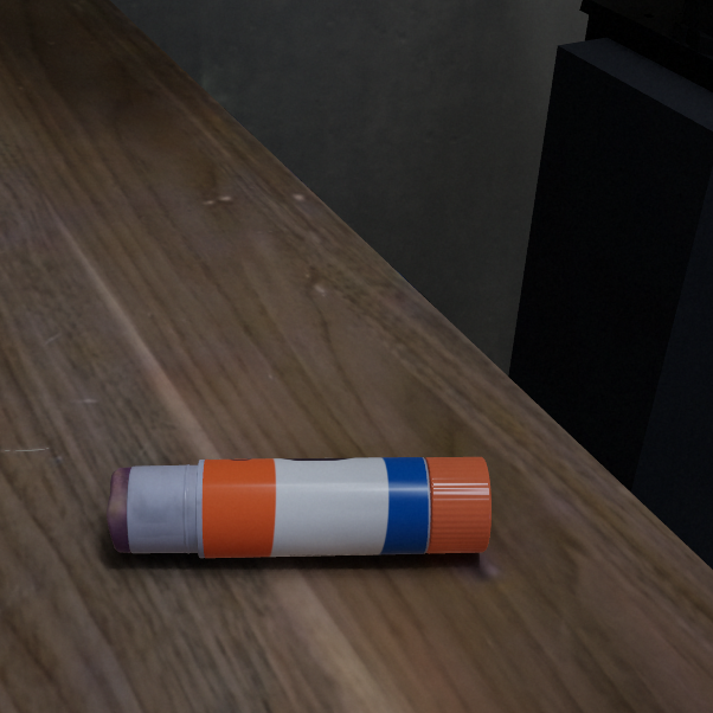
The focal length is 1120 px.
depth to the point at column 447, row 554 (cm): 32.3
the point at column 300, row 667 depth estimate (cm): 28.7
the point at column 533, row 554 or the point at column 91, row 85 farther away: point at column 91, row 85
viewer distance to the point at column 193, row 47 (cm): 103.7
the point at column 473, row 124 depth estimate (cm): 123.4
depth reading for the point at column 456, row 522 (cm): 30.6
the point at column 533, row 554 ↔ the point at column 91, row 85 distance (cm): 38.3
